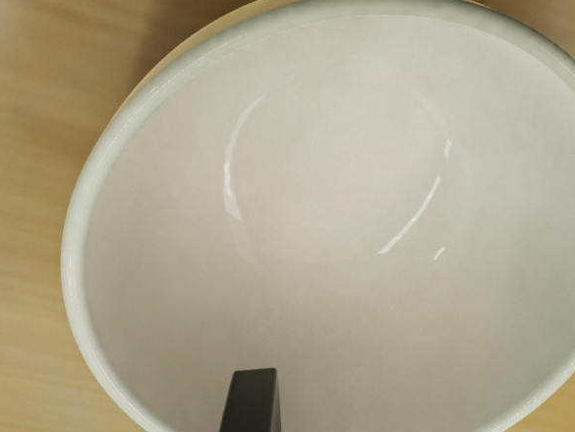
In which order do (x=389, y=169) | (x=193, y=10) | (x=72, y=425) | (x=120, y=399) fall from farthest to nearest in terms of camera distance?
(x=72, y=425) > (x=389, y=169) > (x=193, y=10) > (x=120, y=399)

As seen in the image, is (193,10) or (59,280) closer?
(193,10)

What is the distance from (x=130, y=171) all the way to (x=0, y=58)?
4.5 centimetres

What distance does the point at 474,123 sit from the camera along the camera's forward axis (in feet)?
0.809

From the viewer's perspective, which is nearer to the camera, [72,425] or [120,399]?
[120,399]

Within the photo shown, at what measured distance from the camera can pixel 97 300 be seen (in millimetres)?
212

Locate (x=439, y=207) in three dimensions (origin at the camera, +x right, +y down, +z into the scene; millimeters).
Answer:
(43, -3, 263)

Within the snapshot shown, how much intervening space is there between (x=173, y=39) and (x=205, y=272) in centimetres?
6.2

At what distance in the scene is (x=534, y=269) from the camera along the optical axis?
0.245 metres

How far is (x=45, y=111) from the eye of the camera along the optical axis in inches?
9.71

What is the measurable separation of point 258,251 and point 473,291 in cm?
6.1

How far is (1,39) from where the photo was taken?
0.774ft

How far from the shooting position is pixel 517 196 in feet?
0.814

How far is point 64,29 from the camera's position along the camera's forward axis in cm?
23.6

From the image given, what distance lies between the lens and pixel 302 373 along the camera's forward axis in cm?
26.0

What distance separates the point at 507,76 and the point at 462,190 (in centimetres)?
4.3

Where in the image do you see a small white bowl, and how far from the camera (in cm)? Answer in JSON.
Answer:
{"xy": [464, 152], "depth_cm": 25.3}

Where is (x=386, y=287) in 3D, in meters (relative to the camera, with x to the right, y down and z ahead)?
(0.029, 0.021, 0.270)
